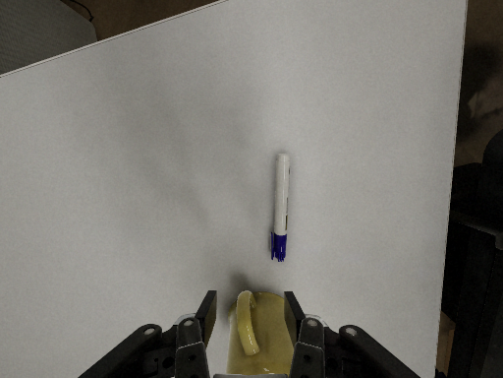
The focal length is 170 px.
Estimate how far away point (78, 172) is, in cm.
19.0
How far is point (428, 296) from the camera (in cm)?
25.6
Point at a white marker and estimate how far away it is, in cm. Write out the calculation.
Pixel: (283, 199)
Endpoints: (280, 235), (283, 153)
Span in the image = √((283 - 280)² + (235 - 153)²) = 82 px
Actual span ≈ 9.4 cm
Depth = focal length · actual span / span in the image = 170 · 9.4 / 82 = 19.5 cm
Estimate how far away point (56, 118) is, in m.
0.173
